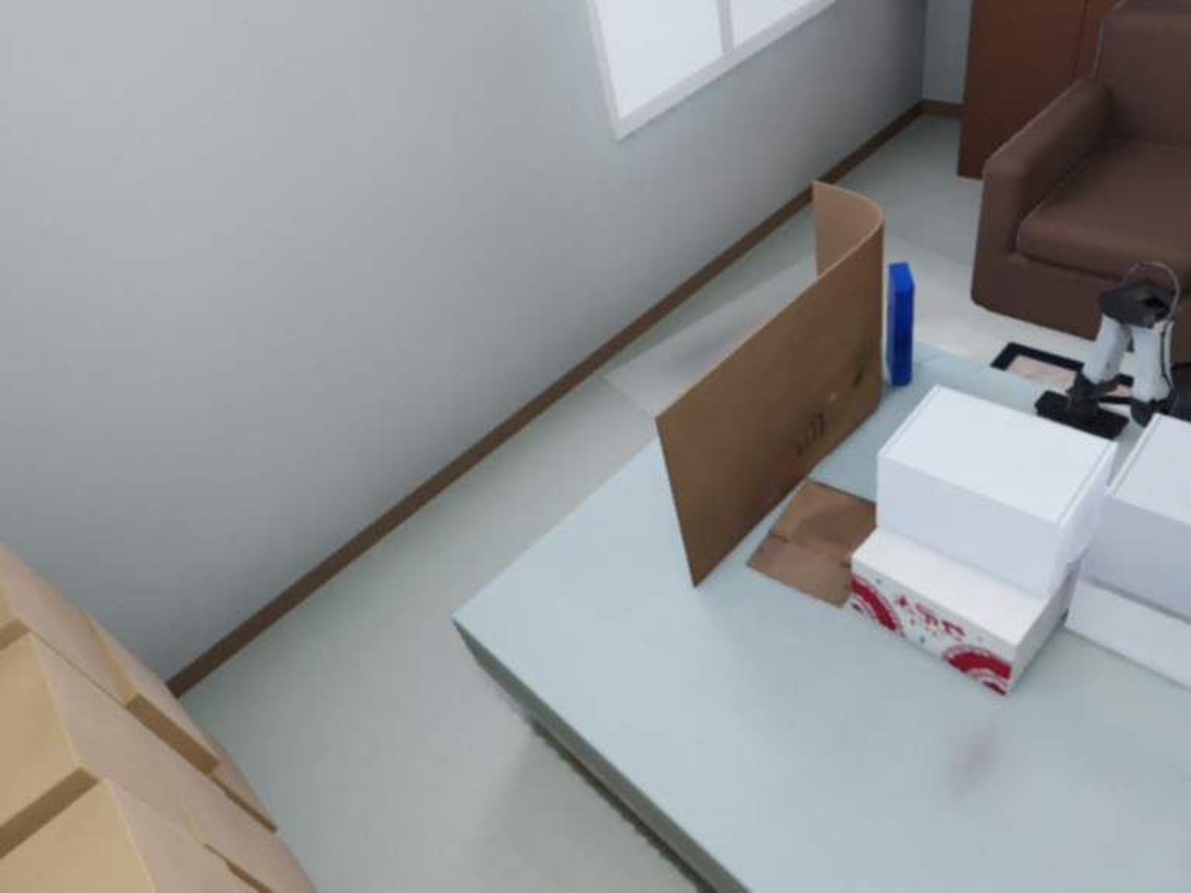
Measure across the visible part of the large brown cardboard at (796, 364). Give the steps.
Actual span ~ 82.9 cm
Endpoints: (682, 535), (883, 237)
Span in pixels = sqrt((883 - 682)**2 + (535 - 237)**2) = 359 px
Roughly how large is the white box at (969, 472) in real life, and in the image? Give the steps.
Actual span ~ 39.8 cm
Endpoints: (891, 437), (1091, 526)
Span in pixels = sqrt((1091 - 891)**2 + (526 - 437)**2) = 219 px
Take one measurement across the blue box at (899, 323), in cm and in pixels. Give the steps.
Actual span ~ 33.9 cm
Endpoints: (898, 385), (901, 262)
Span in pixels = sqrt((901 - 898)**2 + (385 - 262)**2) = 123 px
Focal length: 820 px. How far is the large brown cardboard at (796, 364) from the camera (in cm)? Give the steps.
Distance = focal length * actual span / span in pixels = 820 * 82.9 / 359 = 189.4 cm
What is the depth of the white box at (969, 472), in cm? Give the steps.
Distance = focal length * actual span / span in pixels = 820 * 39.8 / 219 = 149.0 cm
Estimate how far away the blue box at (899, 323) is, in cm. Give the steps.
Distance = focal length * actual span / span in pixels = 820 * 33.9 / 123 = 226.0 cm
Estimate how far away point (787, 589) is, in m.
1.870
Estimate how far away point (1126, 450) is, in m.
1.941
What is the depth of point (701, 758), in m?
1.632
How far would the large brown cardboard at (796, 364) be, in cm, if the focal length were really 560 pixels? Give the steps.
Distance = focal length * actual span / span in pixels = 560 * 82.9 / 359 = 129.3 cm
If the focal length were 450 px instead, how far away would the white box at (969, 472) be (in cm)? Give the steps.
Distance = focal length * actual span / span in pixels = 450 * 39.8 / 219 = 81.8 cm
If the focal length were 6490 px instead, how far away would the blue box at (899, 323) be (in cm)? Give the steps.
Distance = focal length * actual span / span in pixels = 6490 * 33.9 / 123 = 1788.7 cm
